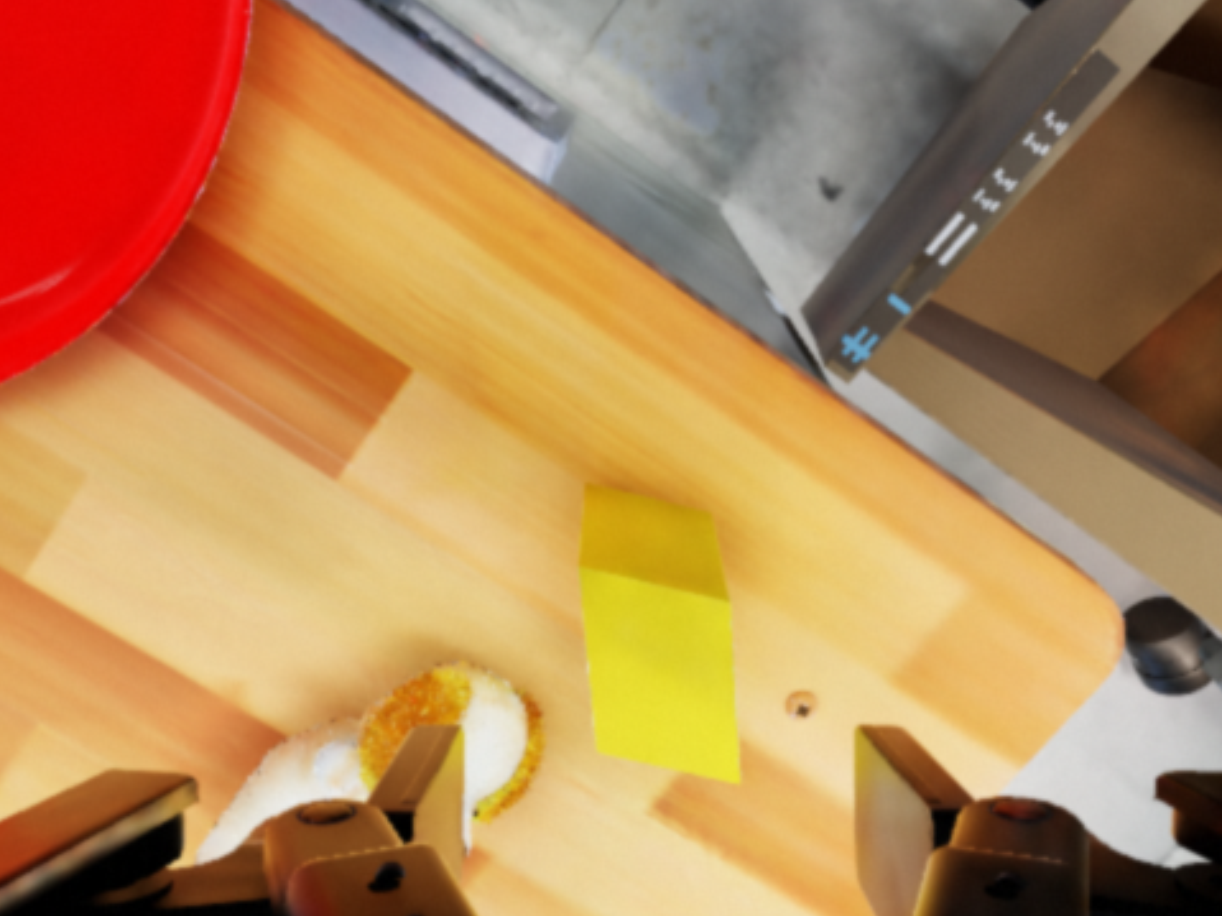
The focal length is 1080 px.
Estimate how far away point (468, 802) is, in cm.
22.5
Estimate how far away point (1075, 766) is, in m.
0.93
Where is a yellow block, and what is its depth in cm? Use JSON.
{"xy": [677, 713], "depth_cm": 20.1}
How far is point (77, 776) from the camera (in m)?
0.25
